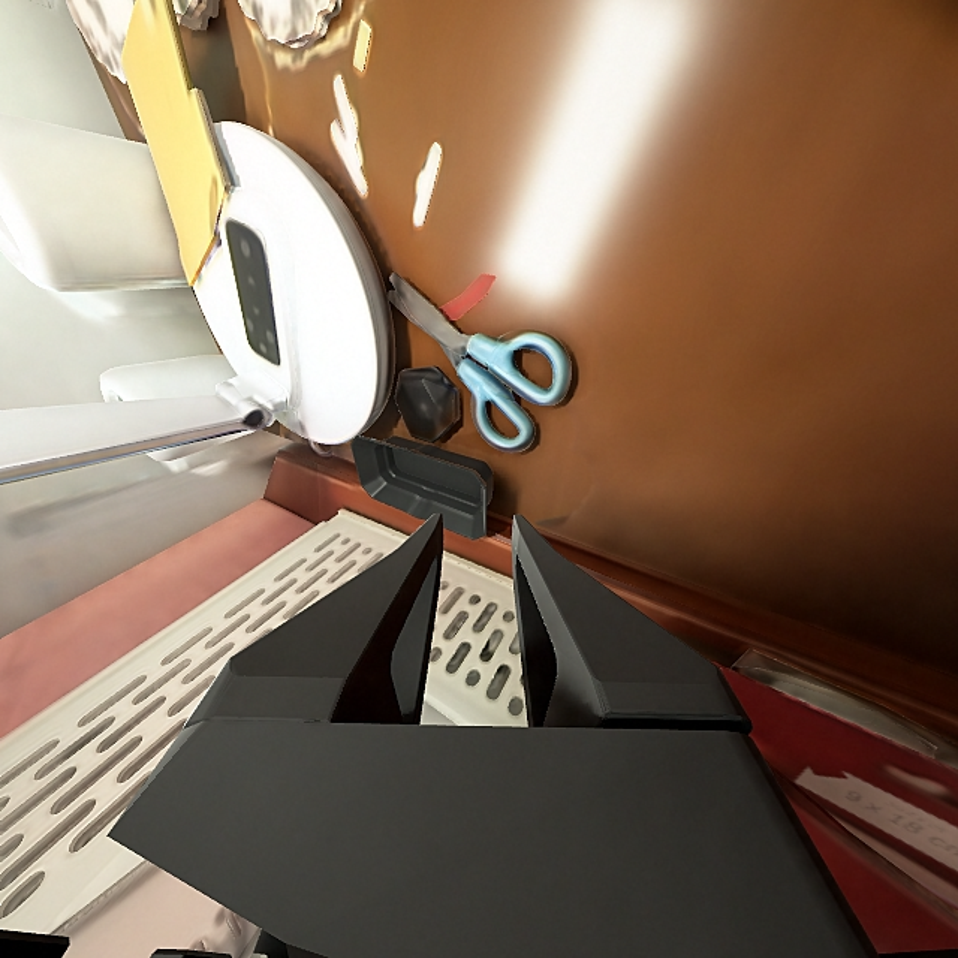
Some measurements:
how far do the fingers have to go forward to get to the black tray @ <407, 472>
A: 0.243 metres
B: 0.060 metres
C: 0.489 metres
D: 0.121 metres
D
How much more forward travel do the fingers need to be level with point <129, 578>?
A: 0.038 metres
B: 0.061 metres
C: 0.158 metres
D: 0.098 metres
D
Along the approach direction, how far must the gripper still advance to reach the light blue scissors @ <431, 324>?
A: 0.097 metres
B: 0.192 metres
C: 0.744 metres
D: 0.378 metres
A
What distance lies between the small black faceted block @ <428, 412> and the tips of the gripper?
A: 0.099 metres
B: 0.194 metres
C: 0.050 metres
A
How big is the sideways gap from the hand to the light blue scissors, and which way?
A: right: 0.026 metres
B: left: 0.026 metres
B
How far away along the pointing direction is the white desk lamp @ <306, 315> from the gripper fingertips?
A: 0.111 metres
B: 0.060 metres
A
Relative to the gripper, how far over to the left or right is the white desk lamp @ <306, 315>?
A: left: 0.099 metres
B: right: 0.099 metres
A
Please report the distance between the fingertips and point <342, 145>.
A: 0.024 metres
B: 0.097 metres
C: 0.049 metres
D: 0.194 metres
D
